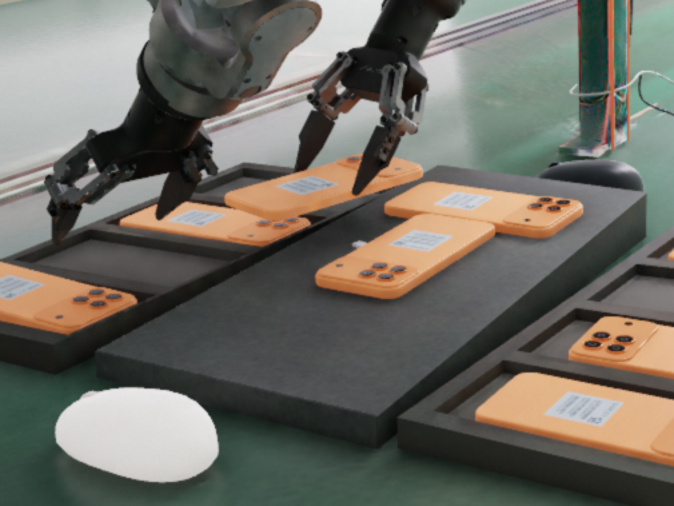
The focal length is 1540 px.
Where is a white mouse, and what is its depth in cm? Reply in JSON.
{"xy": [132, 423], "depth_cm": 92.6}
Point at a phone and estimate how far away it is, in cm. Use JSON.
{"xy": [527, 222], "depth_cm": 127.3}
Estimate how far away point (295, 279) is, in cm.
119.8
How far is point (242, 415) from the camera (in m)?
1.021
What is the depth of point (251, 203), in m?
1.244
